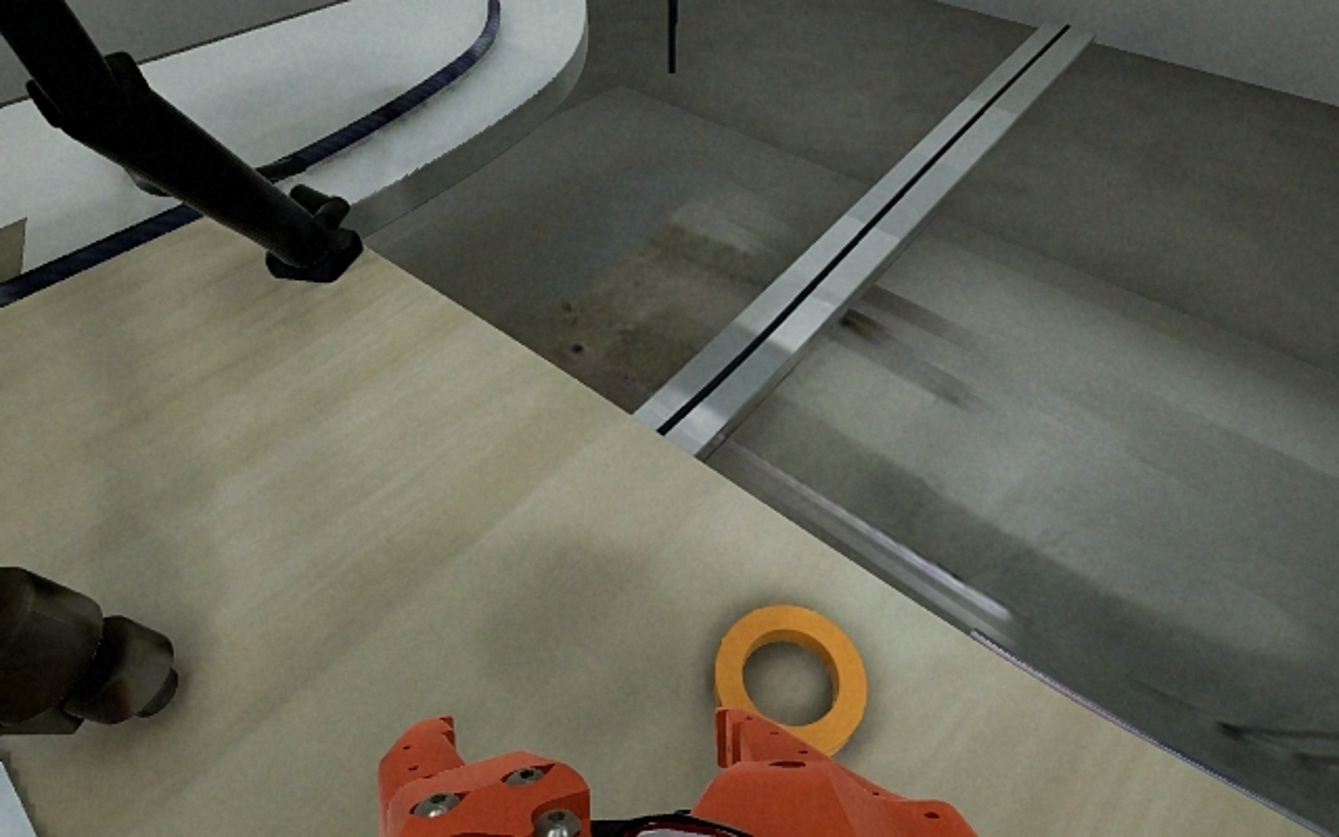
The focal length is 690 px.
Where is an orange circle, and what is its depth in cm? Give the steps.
Position in the image: (827, 645)
Opposite edges: (722, 638), (866, 704)
Size in pixels = sqrt((866 - 722)^2 + (704 - 638)^2) = 158 px
Physical size: about 4.2 cm
Distance from the camera = focal length * physical size / size in pixels = 690 * 4.2 / 158 = 18.3 cm
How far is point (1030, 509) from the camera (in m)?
1.12
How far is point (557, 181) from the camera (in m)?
1.76
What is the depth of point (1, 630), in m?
0.15
